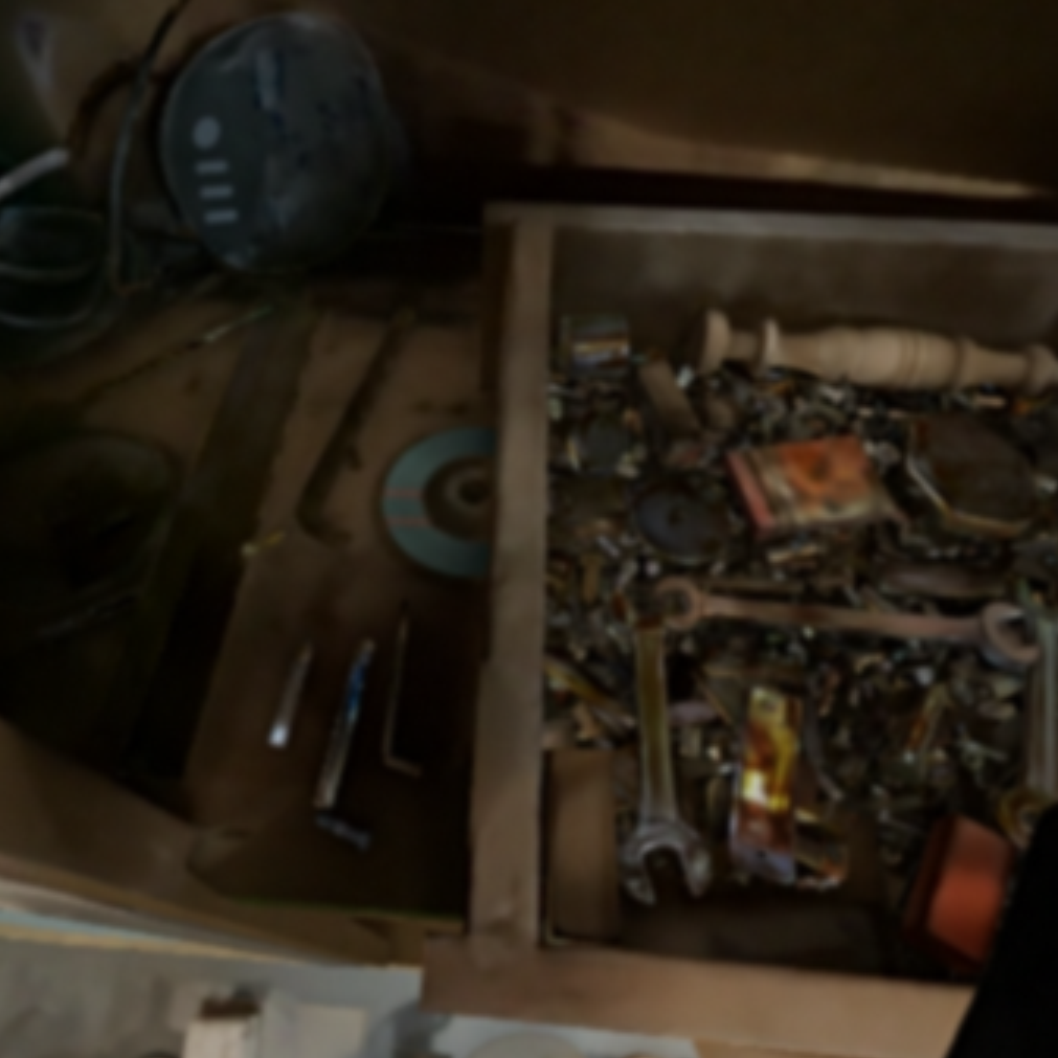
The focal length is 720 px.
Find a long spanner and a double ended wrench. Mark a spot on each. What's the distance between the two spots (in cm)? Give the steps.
Long spanner: at (918, 629), depth: about 29.2 cm
Double ended wrench: at (1006, 811), depth: about 25.9 cm
Gap in the image plane: about 6.2 cm
Depth gap = 29.2 - 25.9 = 3.3 cm
Total distance = sqrt(gap in the image plane^2 + depth gap^2) = sqrt(6.2^2 + 3.3^2) = 7.0 cm
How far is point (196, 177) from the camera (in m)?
0.444
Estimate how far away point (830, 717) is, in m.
0.289
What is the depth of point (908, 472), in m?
0.328
